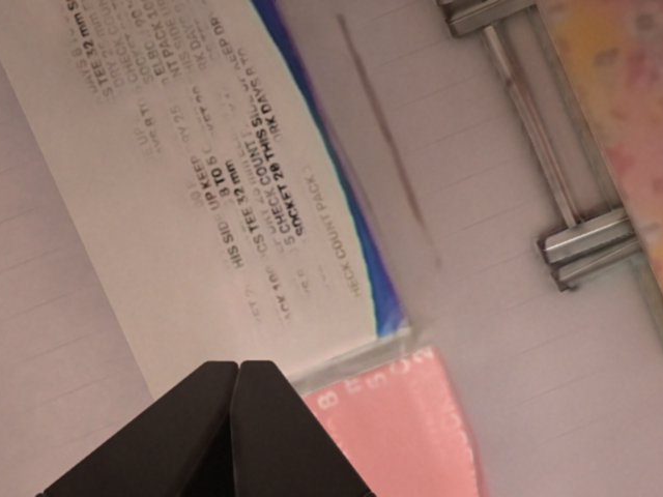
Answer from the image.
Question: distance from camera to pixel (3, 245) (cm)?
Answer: about 107.1 cm

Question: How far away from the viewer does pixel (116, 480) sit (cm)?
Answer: about 7.0 cm

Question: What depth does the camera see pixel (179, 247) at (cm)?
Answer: about 107.5 cm

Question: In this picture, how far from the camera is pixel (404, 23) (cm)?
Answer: about 108.8 cm

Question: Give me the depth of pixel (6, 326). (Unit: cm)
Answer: about 107.0 cm

